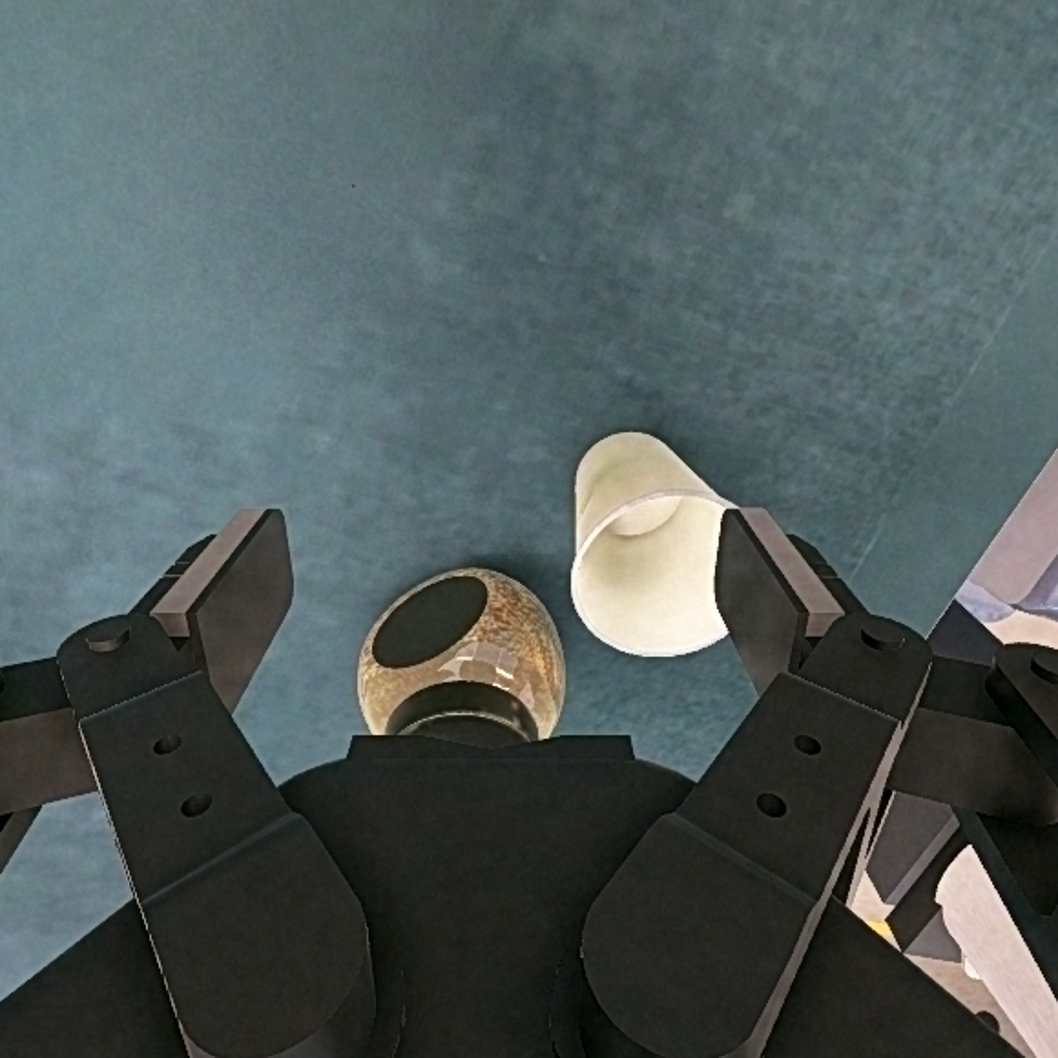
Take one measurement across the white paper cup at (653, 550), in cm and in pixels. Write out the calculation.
Real span ≈ 9.3 cm
Edge pixels: (648, 656), (660, 440)
Apparent span = √((660 − 648)² + (656 − 440)²) = 216 px
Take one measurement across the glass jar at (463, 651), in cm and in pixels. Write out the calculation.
Real span ≈ 9.2 cm
Edge pixels: (361, 649), (563, 654)
Apparent span = √((563 − 361)² + (654 − 649)²) = 202 px
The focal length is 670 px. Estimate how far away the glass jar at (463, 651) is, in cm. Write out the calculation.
Depth = focal length × real span ÷ apparent span = 670 × 9.2 ÷ 202 = 30.5 cm
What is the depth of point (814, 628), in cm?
9.6
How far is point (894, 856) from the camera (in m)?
0.473
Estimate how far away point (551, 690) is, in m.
0.293
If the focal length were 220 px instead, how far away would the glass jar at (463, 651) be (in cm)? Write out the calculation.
Depth = focal length × real span ÷ apparent span = 220 × 9.2 ÷ 202 = 10.0 cm
